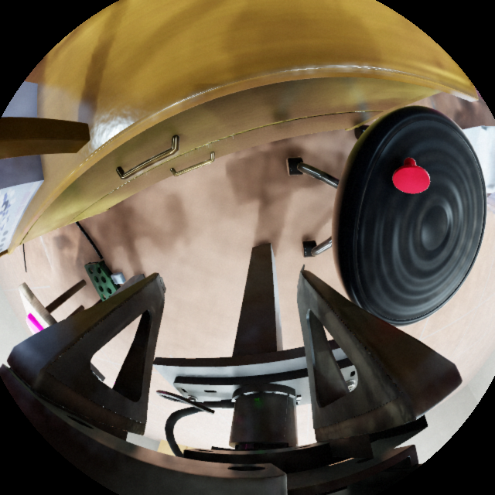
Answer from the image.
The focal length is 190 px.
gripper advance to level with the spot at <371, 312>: 2.4 in.
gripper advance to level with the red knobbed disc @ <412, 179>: 3.0 in.
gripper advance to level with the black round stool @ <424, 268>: 3.0 in.
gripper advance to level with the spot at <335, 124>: 12.9 in.
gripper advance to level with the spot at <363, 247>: 3.4 in.
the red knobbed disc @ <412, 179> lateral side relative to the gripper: Right.
